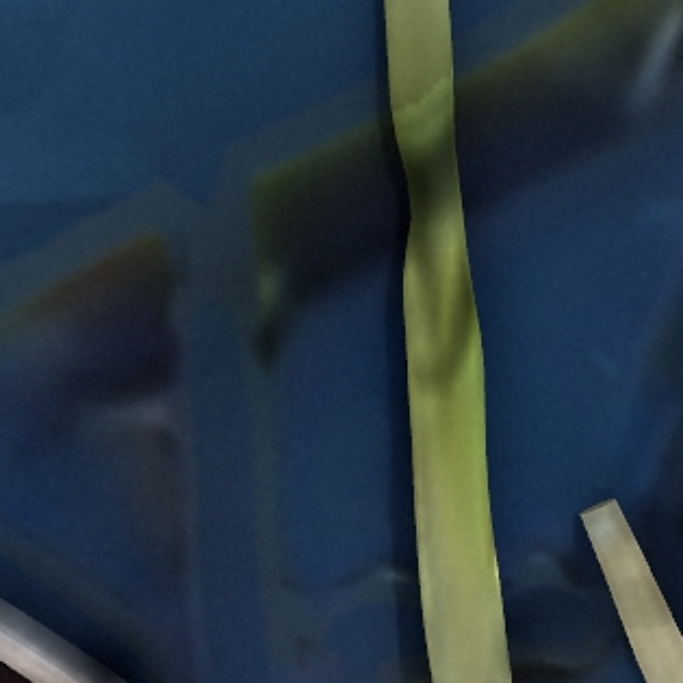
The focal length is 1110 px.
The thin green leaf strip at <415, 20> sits 5.4 inches from the camera.
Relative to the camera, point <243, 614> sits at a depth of 5.7 inches.
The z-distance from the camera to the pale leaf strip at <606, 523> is 5.6 inches.
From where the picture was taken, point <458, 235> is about 5.5 inches away.
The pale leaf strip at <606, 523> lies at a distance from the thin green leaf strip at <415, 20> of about 2.6 inches.
